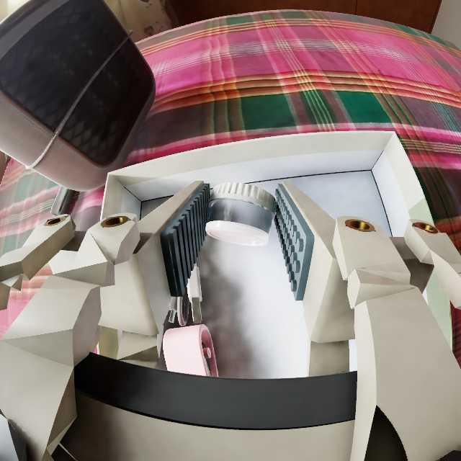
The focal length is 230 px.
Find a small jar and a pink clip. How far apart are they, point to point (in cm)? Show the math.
Small jar: at (230, 219), depth ≈ 8.2 cm
Pink clip: at (192, 360), depth ≈ 8.5 cm
Gap across the image ≈ 6.2 cm
Depth gap = 8.5 − 8.2 = 0.3 cm
Straight-line distance = √(gap across the image² + depth gap²) = √(6.2² + 0.3²) = 6.2 cm
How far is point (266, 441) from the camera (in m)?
0.012
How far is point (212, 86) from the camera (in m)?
0.166
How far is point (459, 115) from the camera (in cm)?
12.1
